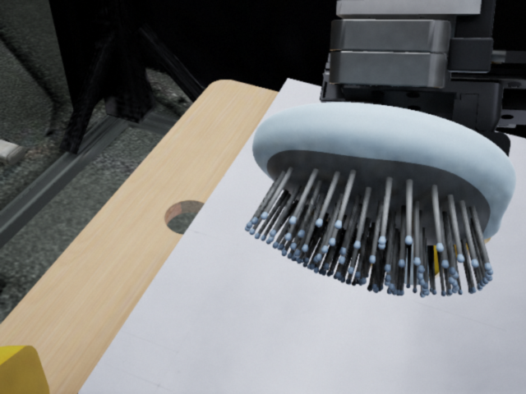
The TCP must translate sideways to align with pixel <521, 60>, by 9.6 centimeters right.
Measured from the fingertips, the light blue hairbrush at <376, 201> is 6.1 centimeters away.
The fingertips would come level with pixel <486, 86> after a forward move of 17.6 centimeters.
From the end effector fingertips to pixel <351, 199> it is 6.2 centimeters.
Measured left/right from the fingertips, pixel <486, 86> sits 8.1 centimeters right.
